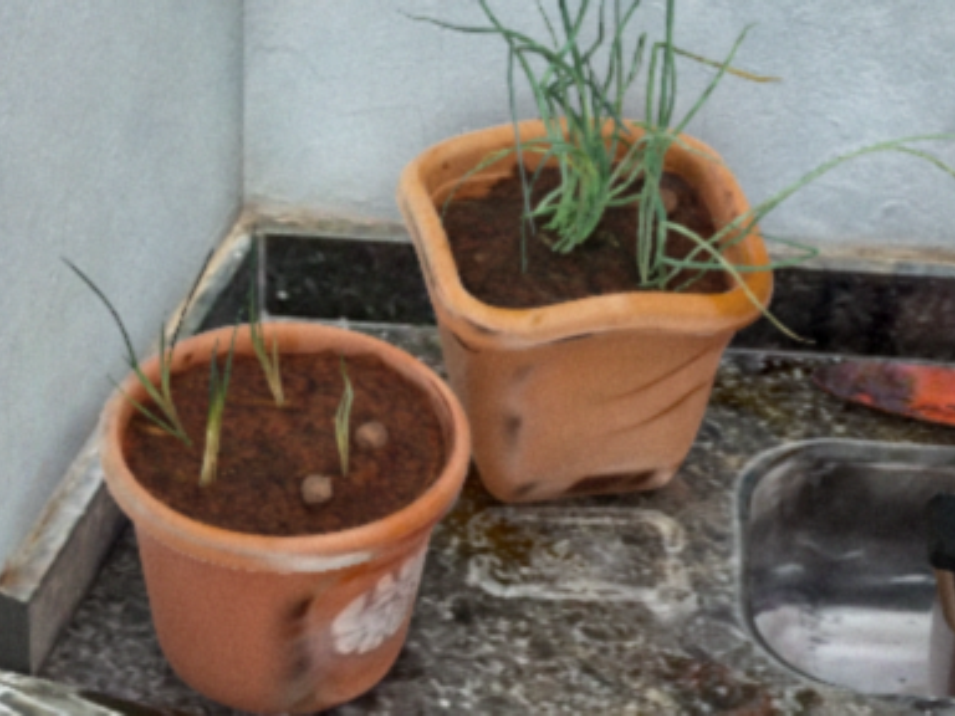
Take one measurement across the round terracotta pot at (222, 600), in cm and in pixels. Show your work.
True size ≈ 31.6 cm
Edge pixels: (251, 276), (336, 705)
Size in the image = √((336 − 251)² + (705 − 276)²) = 437 px
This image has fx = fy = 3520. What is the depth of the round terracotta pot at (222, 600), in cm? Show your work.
Depth = focal length × true size ÷ size in the image = 3520 × 31.6 ÷ 437 = 254.5 cm
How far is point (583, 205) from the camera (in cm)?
262.7
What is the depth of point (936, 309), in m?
2.879
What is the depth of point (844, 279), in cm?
286.6
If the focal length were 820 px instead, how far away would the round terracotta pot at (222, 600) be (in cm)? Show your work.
Depth = focal length × true size ÷ size in the image = 820 × 31.6 ÷ 437 = 59.3 cm
